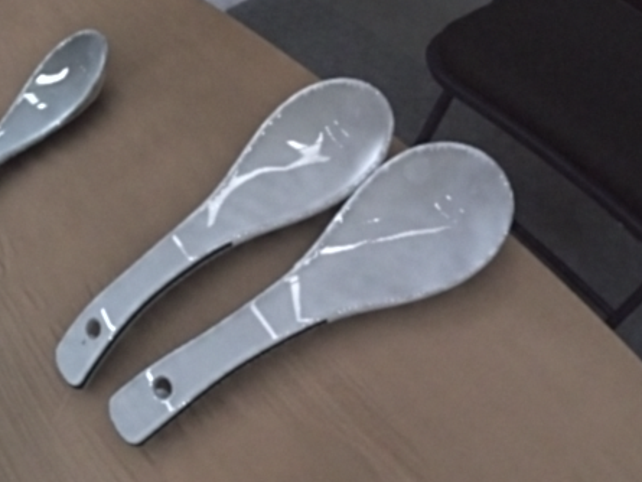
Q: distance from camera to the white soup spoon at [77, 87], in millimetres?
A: 192 millimetres
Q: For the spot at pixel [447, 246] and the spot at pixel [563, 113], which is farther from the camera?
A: the spot at pixel [563, 113]
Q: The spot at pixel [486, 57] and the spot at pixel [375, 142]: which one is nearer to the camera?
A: the spot at pixel [375, 142]
